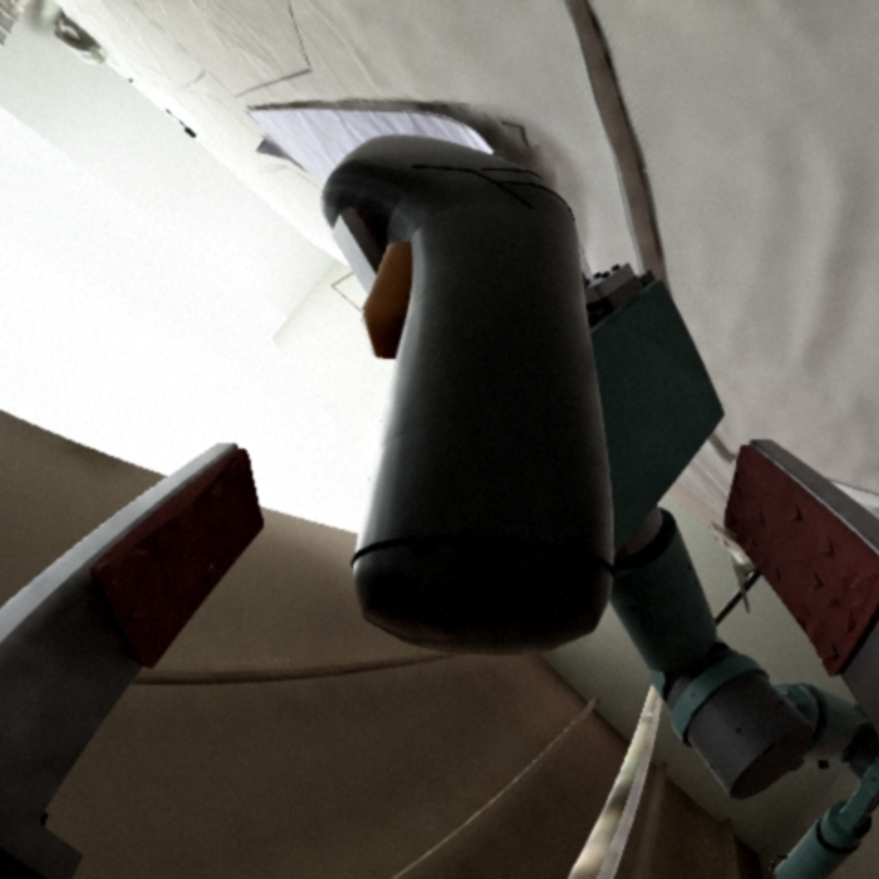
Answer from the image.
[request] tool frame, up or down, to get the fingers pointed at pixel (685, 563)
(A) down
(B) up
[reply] A
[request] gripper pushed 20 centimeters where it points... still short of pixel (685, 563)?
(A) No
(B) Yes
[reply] A
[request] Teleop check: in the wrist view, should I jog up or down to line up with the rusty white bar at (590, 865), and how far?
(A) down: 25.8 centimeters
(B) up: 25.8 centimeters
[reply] A
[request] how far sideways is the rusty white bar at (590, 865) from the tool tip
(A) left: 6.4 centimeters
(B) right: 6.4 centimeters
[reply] B
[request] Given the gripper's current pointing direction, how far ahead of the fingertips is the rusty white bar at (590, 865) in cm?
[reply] 1.0 centimeters
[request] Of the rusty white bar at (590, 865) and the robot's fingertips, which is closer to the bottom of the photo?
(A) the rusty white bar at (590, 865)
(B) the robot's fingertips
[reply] A
